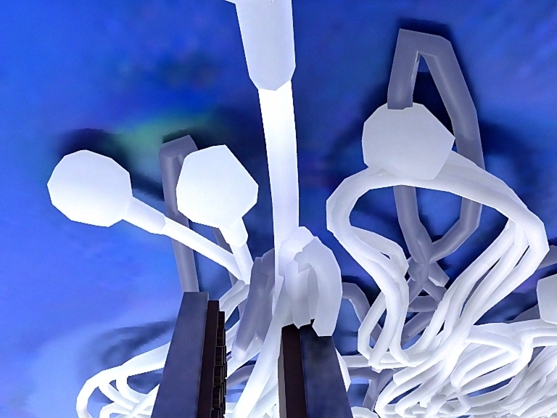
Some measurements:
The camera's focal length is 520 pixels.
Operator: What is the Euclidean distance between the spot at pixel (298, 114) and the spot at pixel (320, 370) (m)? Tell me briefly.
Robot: roughly 0.047 m
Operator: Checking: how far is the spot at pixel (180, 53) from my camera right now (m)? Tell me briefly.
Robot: It's about 0.087 m away.
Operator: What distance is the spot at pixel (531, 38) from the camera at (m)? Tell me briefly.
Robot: About 0.089 m from the camera.
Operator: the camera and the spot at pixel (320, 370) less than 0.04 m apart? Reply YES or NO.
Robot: NO
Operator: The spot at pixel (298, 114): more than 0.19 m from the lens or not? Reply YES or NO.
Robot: NO
